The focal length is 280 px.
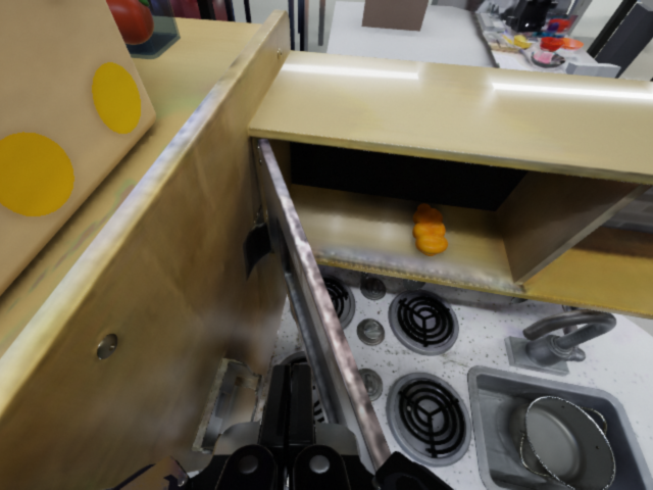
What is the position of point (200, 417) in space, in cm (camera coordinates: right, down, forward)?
(-10.2, 13.7, 21.9)

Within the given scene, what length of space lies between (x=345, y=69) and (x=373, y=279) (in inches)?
16.36

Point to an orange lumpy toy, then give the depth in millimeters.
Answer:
[423, 219], 385 millimeters

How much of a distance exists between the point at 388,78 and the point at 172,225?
252 millimetres

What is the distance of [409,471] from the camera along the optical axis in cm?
6.5

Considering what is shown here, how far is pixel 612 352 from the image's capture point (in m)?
0.583

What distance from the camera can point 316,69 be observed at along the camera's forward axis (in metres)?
0.288

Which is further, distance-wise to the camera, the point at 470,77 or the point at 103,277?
the point at 470,77

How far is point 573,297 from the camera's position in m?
0.360

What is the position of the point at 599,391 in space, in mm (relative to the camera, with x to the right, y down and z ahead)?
(471, 255, 537)

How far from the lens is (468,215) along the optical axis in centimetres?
42.7

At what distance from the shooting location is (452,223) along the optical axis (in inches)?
16.40

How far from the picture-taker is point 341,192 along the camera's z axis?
43.8 centimetres

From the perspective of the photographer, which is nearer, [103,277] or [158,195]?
[103,277]

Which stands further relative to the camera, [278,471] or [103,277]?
[103,277]

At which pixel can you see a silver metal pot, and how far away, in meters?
[552,442], 0.544 meters

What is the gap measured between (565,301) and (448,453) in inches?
11.46

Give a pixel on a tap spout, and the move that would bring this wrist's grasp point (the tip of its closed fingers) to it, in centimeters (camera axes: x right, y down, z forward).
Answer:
(603, 326), offset (39.3, 5.5, 31.5)

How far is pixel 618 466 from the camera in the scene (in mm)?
500

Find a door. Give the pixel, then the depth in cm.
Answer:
[327, 336], 14.6 cm

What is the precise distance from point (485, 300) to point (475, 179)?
0.336 m
